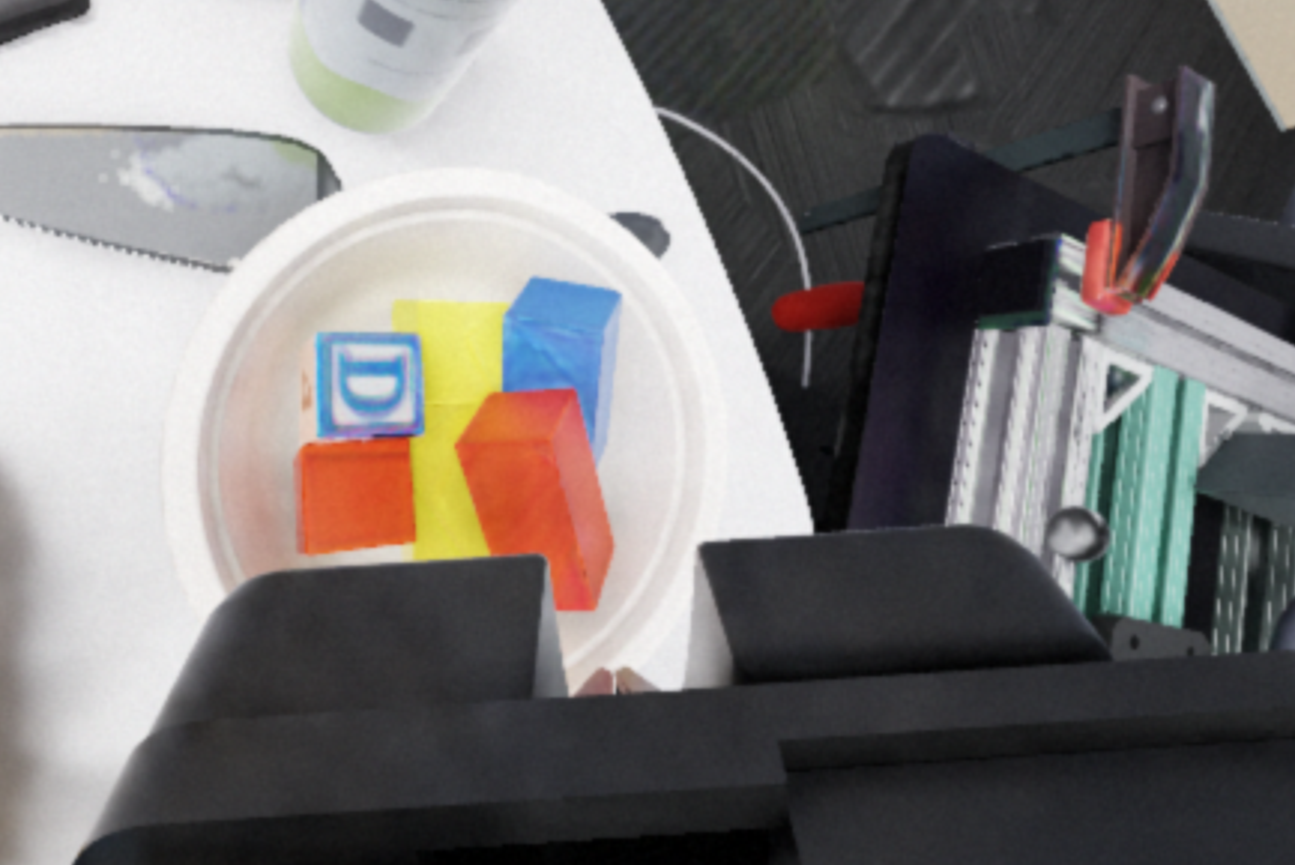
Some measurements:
Q1. Ignore everything else; how wide is the letter block seen at (336, 405)?
A1. Approximately 0.035 m.

Q2. What's the z-distance of the metal cake server from the camera?
A2. It's roughly 0.240 m from the lens.

Q3. How much distance separates the camera from the red block seen at (533, 444)?
A3. 0.213 m or so.

Q4. The blue block seen at (560, 345) is how far from the camera?
A4. That's 0.230 m.

